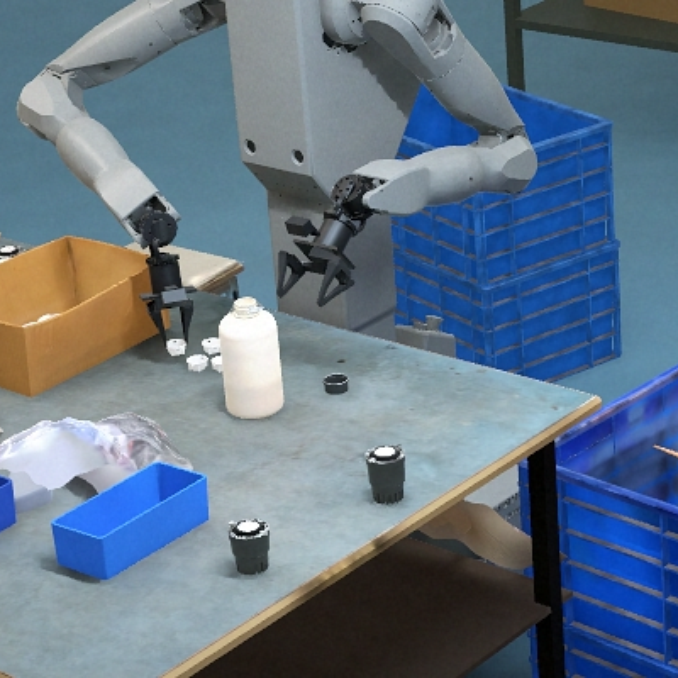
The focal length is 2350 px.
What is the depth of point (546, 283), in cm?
600.3
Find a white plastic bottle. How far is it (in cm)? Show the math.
Location: (258, 339)
Edge pixels: (244, 297), (256, 418)
Size in pixels = √((256 − 244)² + (418 − 297)²) = 122 px
True size ≈ 21.5 cm
Distance = focal length × true size / size in pixels = 2350 × 21.5 / 122 = 414.1 cm
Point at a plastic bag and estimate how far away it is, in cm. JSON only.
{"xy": [38, 466], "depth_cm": 387.9}
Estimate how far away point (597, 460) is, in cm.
453.2
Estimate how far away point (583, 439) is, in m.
4.488
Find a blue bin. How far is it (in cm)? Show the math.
Location: (83, 548)
Edge pixels: (57, 562), (206, 477)
Size in pixels = √((206 − 57)² + (562 − 477)²) = 172 px
True size ≈ 27.4 cm
Distance = focal length × true size / size in pixels = 2350 × 27.4 / 172 = 374.4 cm
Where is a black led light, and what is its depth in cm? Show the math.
Location: (394, 463)
Edge pixels: (385, 446), (385, 503)
Size in pixels = 503 − 446 = 57 px
True size ≈ 9.2 cm
Distance = focal length × true size / size in pixels = 2350 × 9.2 / 57 = 379.3 cm
